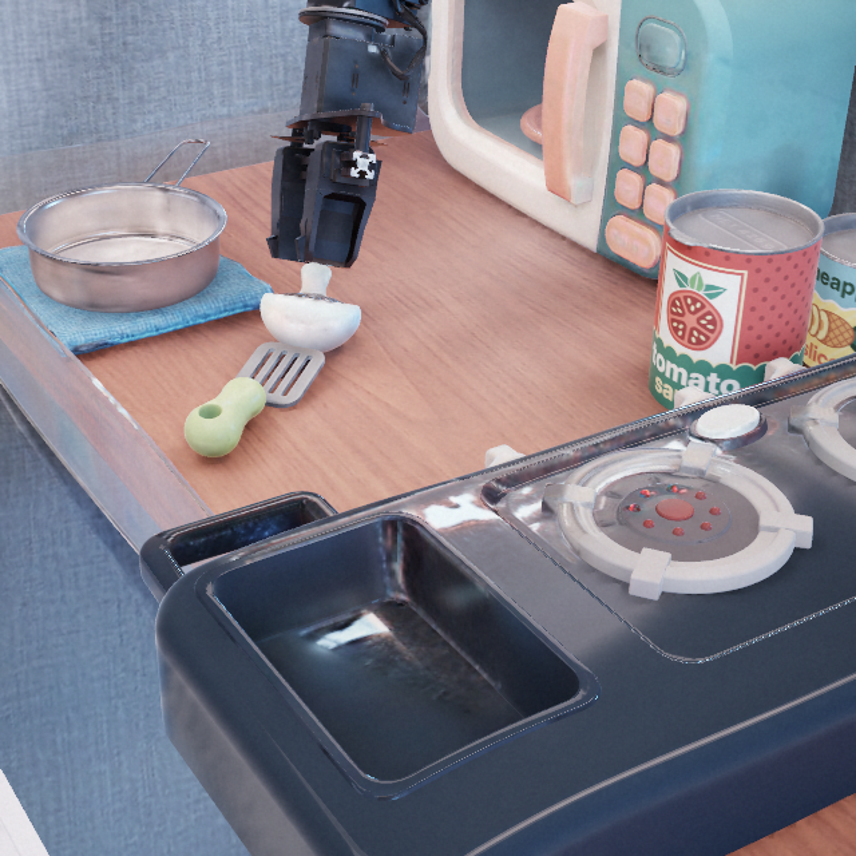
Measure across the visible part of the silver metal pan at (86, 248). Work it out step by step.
Actual size ≈ 9.6 cm
Edge pixels: (36, 282), (220, 205)
Size in pixels = sqrt((220 - 36)^2 + (282 - 205)^2) = 199 px
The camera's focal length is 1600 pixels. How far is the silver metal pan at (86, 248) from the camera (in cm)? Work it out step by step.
Depth = focal length * actual size / size in pixels = 1600 * 9.6 / 199 = 77.2 cm
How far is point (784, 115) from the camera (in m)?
0.758
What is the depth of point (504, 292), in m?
0.787
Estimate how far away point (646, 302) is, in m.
0.780
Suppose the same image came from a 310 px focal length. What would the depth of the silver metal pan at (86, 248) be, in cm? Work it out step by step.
Depth = focal length * actual size / size in pixels = 310 * 9.6 / 199 = 15.0 cm
